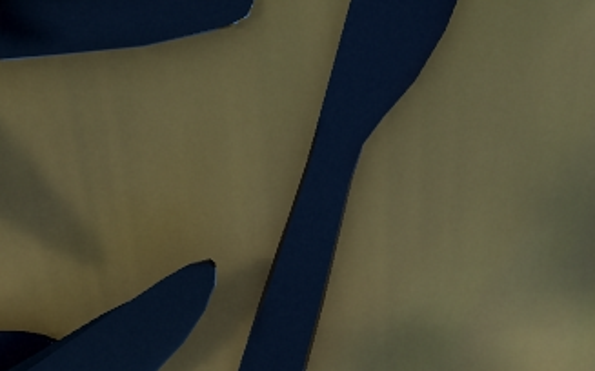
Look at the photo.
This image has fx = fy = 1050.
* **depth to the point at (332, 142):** 18.3 centimeters
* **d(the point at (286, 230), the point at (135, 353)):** 3.5 centimeters
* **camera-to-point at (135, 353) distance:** 18.8 centimeters
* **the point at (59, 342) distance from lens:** 19.1 centimeters
